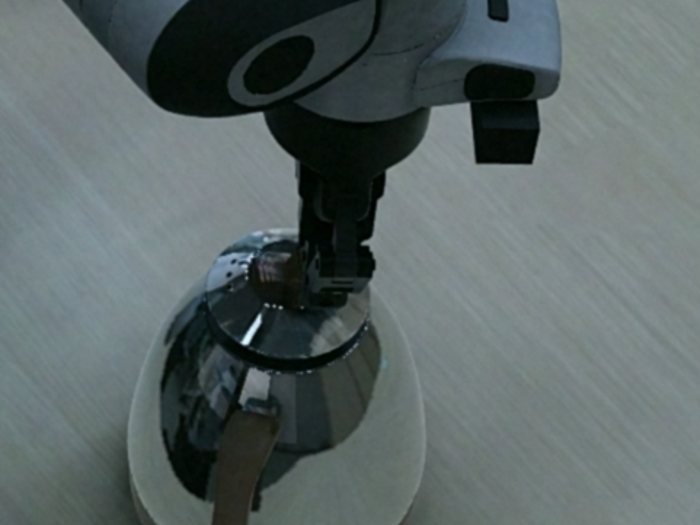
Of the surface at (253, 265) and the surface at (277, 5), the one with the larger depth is the surface at (253, 265).
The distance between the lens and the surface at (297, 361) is 1.70 m.
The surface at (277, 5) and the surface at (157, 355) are 0.39 m apart.
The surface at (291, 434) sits 1.55 m from the camera.
